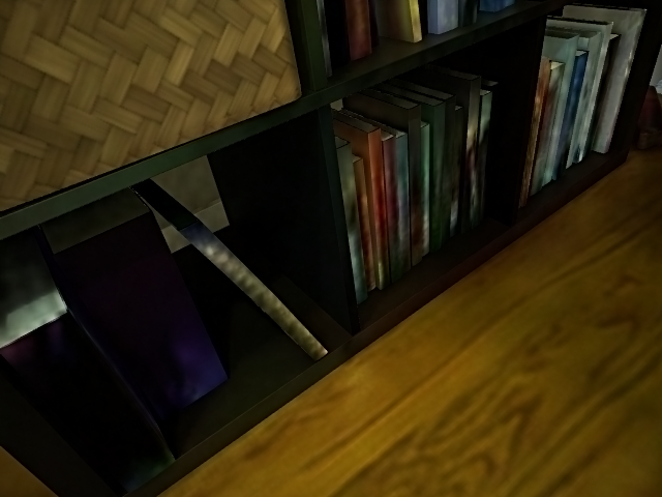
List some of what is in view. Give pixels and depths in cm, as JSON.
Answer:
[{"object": "dark rectangular block", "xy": [107, 272], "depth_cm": 44.6}, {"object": "thin leaning book", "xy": [236, 267], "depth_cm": 47.3}]

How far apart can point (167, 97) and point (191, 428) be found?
1.328 ft

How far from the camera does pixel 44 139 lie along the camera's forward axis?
318 mm

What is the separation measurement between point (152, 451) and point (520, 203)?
27.55 inches

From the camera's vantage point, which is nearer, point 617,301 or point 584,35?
point 617,301

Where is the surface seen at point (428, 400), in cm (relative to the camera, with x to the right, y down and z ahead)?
(12.8, 19.8, 60.1)

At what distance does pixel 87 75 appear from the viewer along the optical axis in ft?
1.04

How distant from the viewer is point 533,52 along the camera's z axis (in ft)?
2.01

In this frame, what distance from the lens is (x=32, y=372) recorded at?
38.8cm

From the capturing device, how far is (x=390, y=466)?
1.776 feet

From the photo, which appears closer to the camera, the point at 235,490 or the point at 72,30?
the point at 72,30

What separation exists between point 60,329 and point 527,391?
1.757 feet

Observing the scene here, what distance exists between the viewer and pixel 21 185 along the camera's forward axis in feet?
1.06

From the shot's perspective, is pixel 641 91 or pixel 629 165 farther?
pixel 629 165

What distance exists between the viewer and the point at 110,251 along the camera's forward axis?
0.44m

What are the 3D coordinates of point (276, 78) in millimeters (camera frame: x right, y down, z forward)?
(-47, -147, 397)

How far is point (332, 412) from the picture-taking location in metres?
0.60

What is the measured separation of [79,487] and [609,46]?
3.298 feet
